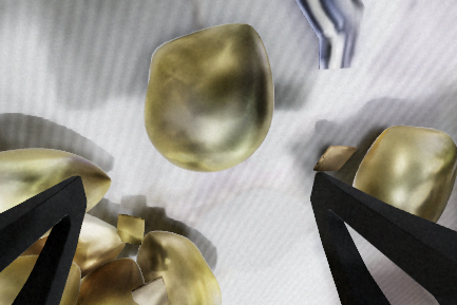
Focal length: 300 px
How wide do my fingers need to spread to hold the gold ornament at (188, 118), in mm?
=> About 64 millimeters.
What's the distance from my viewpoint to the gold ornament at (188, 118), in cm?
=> About 14.6 centimeters.
